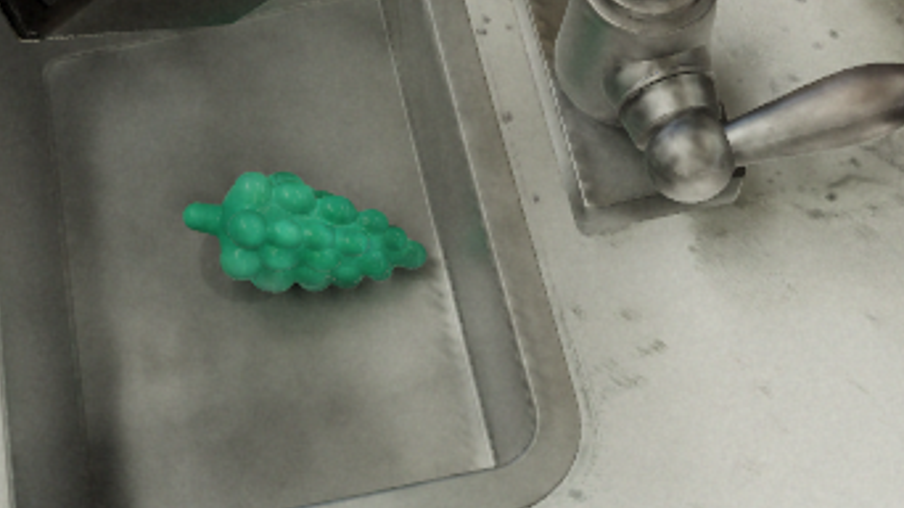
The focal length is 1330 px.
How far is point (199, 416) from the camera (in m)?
0.476
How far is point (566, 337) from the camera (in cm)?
40.3
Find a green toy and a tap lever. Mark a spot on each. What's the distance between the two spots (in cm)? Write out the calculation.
Green toy: at (297, 242), depth ≈ 46.1 cm
Tap lever: at (799, 117), depth ≈ 36.2 cm
Gap in the image plane ≈ 14.1 cm
Depth gap = 46.1 - 36.2 = 9.9 cm
Straight-line distance = √(gap in the image plane² + depth gap²) = √(14.1² + 9.9²) = 17.2 cm
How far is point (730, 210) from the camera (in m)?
0.413
